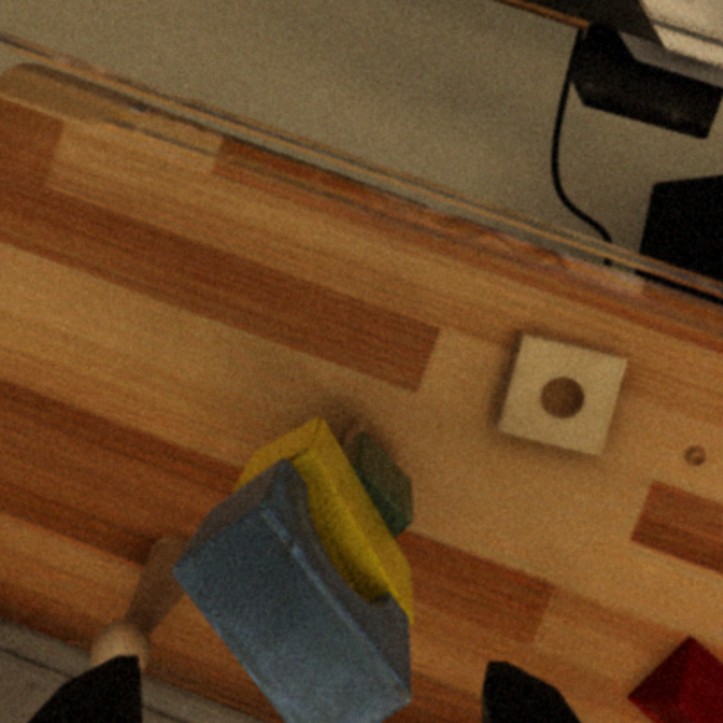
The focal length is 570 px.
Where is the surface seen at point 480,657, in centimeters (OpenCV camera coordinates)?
(5.2, 12.5, 28.8)

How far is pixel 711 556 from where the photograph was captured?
27.1 cm

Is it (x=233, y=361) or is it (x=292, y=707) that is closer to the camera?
(x=292, y=707)

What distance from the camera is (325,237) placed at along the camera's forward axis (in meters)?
0.243

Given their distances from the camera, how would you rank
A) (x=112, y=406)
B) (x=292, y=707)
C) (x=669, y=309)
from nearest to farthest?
(x=292, y=707), (x=669, y=309), (x=112, y=406)

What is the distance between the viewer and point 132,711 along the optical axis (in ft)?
0.314

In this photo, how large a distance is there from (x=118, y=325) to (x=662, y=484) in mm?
247

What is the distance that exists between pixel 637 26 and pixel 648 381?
145 millimetres

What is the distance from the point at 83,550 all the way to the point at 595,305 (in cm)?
25.5

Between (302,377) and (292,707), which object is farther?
(302,377)

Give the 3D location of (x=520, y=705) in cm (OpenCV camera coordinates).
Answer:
(2.3, 4.7, 9.5)

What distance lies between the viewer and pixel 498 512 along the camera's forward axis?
0.888ft

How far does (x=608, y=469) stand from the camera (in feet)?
0.863

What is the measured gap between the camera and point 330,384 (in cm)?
26.0

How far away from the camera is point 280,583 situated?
153 mm

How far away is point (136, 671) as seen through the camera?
98 millimetres

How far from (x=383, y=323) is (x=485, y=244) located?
5.6 centimetres
